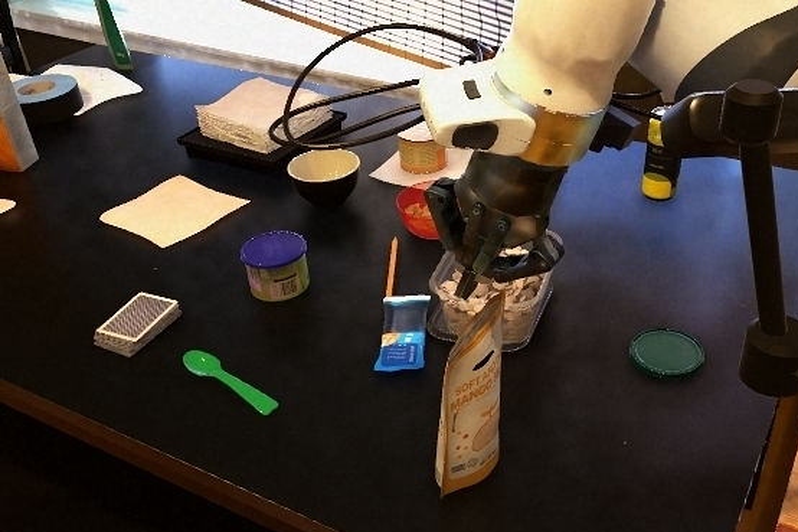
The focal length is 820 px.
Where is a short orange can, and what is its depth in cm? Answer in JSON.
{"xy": [427, 153], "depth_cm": 138.8}
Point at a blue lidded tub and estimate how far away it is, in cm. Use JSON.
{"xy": [267, 280], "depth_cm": 110.4}
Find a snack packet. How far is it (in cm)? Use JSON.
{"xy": [460, 466], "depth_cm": 82.6}
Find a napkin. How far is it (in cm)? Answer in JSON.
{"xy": [151, 214], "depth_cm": 132.7}
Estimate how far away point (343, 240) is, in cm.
125.0
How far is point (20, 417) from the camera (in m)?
1.390
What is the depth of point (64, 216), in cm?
134.0
